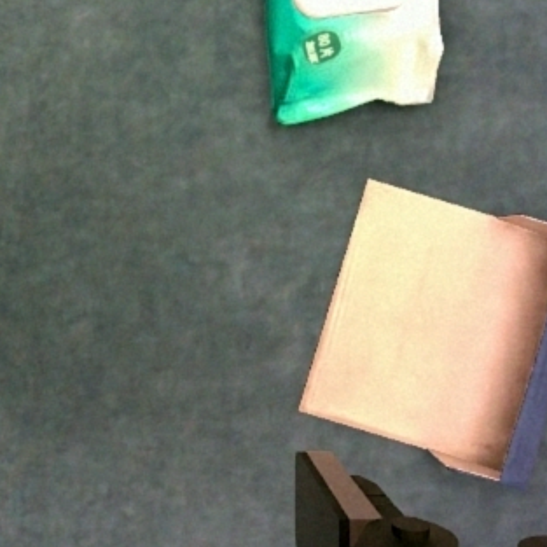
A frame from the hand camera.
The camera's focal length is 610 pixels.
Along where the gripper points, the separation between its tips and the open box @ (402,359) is 0.270 m.
